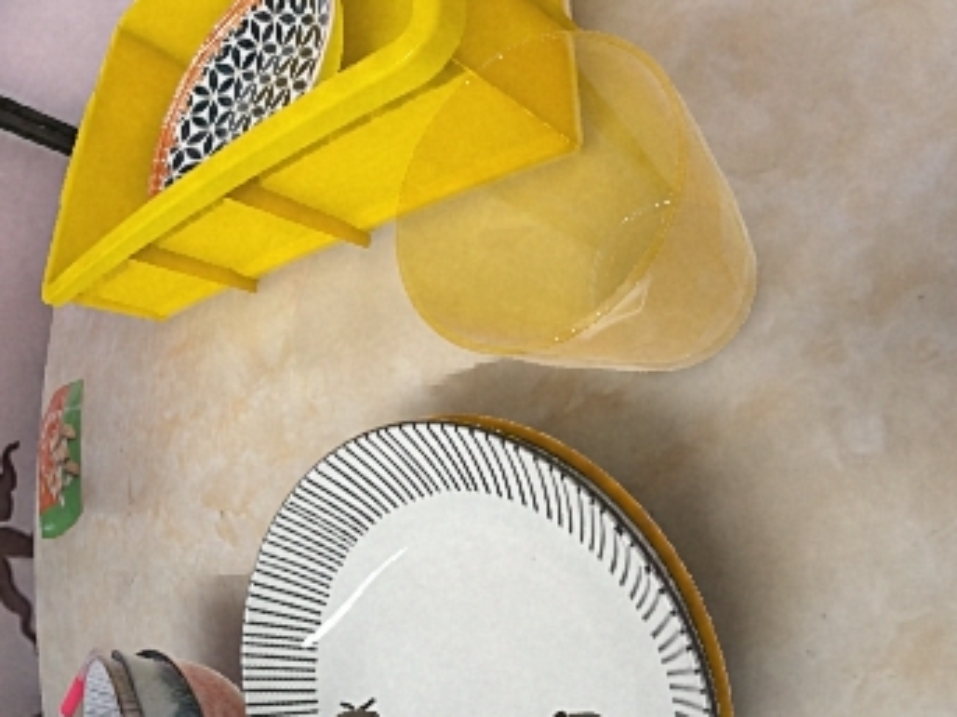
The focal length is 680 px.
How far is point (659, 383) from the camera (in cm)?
22.4
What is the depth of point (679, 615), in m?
0.150
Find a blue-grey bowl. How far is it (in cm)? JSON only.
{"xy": [160, 707], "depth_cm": 22.3}
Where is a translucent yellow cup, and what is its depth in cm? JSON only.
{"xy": [498, 216], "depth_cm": 21.1}
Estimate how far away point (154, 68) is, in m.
0.467
